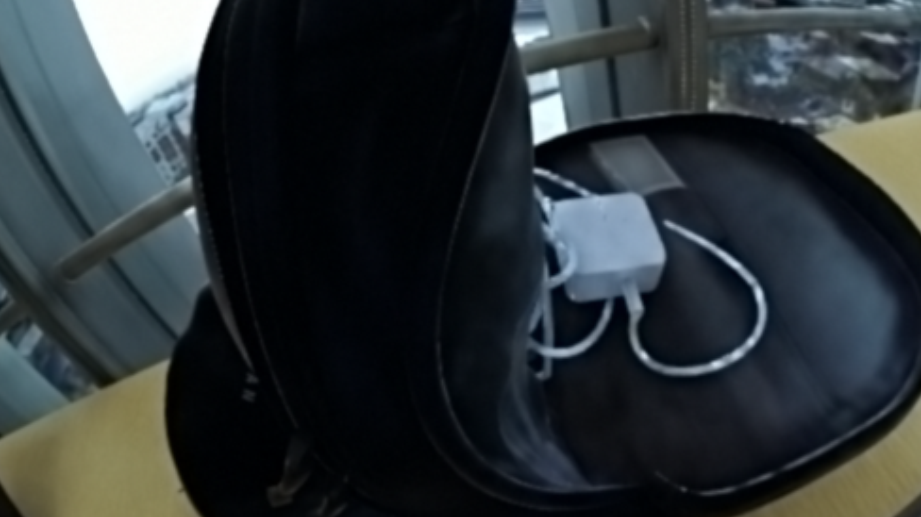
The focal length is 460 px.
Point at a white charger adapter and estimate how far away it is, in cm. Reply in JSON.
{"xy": [612, 250], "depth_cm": 24.2}
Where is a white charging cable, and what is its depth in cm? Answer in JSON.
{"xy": [540, 302], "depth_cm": 20.8}
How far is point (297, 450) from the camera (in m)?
0.08
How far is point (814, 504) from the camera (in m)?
0.25
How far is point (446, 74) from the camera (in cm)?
7.2
